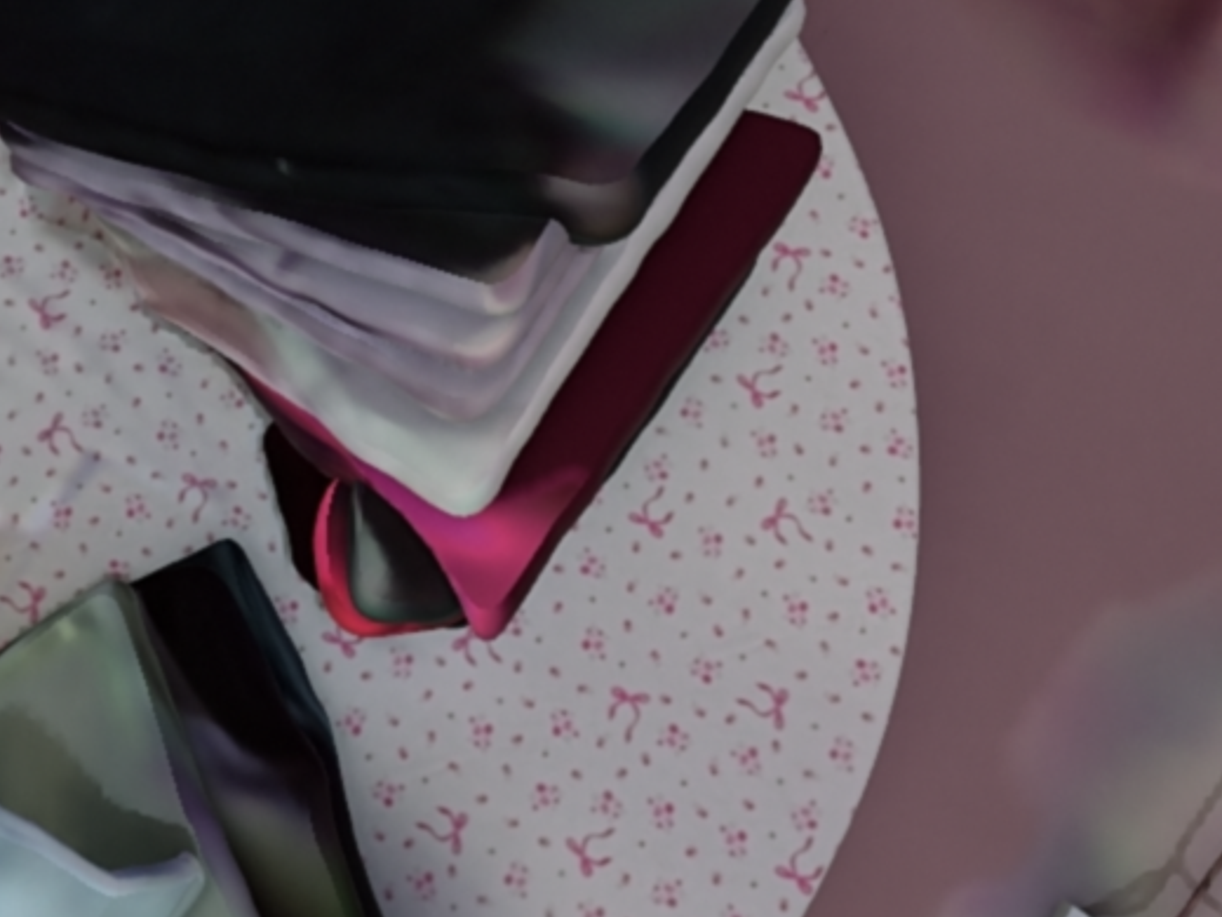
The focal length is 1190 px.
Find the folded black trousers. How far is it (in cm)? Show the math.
Position in the image: (212, 657)
Endpoints: (225, 838), (330, 805)
Apparent span = sqrt((330 - 225)^2 + (838 - 805)^2) = 110 px
True span ≈ 5.8 cm
Depth = focal length * true span / apparent span = 1190 * 5.8 / 110 = 62.7 cm
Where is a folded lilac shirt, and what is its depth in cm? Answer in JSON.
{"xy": [417, 316], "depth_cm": 52.4}
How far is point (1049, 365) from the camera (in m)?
0.788
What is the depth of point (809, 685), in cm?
69.9
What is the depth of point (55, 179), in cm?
60.8
